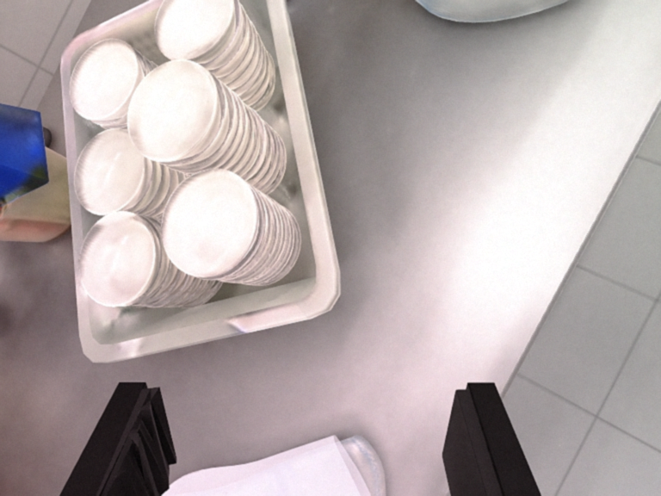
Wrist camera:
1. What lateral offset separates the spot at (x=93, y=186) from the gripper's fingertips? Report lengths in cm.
19.8 left
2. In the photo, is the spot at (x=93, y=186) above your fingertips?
yes
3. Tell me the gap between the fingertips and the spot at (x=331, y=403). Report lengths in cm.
31.5
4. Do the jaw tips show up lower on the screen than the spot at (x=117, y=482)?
no
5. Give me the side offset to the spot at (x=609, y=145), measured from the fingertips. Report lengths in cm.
23.2 right
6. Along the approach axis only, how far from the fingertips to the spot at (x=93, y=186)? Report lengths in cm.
29.1
